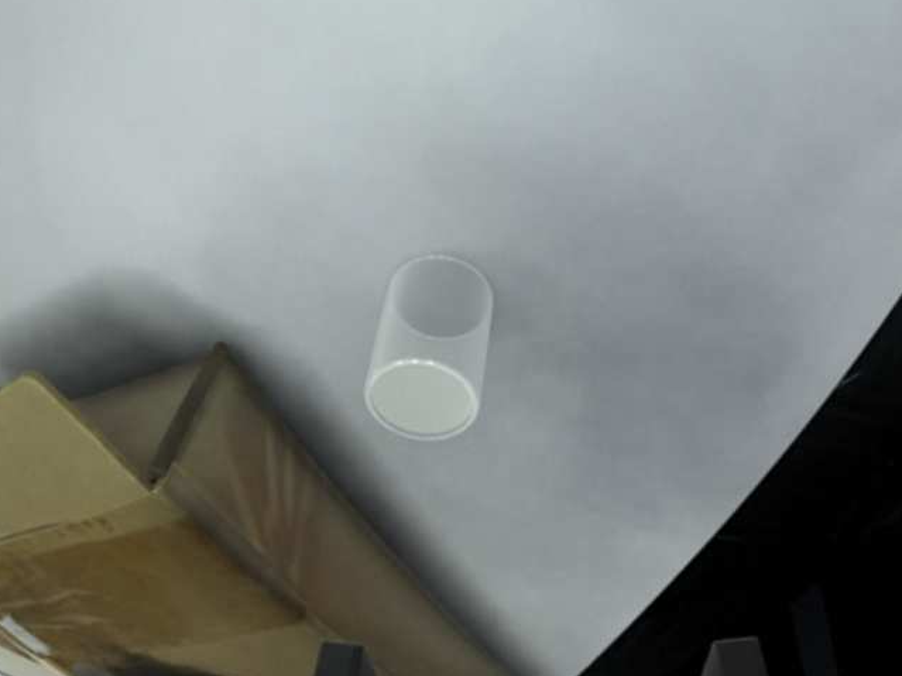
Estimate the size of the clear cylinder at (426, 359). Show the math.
Actual size ≈ 3.9 cm
Edge pixels: (416, 438), (441, 255)
Size in the image = √((441 - 416)² + (438 - 255)²) = 185 px
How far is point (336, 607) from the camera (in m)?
0.169
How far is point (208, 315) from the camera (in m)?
0.151
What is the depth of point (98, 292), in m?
0.147
